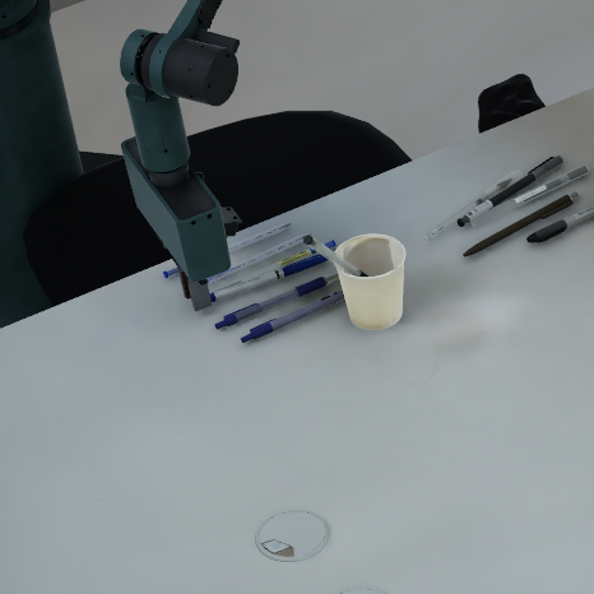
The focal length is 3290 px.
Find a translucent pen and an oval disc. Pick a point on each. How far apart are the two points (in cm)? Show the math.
Translucent pen: at (518, 202), depth ≈ 327.5 cm
Oval disc: at (302, 539), depth ≈ 291.9 cm
Gap across the image ≈ 37.7 cm
Depth gap = 327.5 - 291.9 = 35.6 cm
Straight-line distance = sqrt(gap across the image^2 + depth gap^2) = sqrt(37.7^2 + 35.6^2) = 51.9 cm
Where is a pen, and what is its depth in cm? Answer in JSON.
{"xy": [330, 278], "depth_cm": 320.5}
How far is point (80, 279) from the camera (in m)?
3.717
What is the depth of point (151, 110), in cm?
302.5
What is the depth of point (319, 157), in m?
3.851
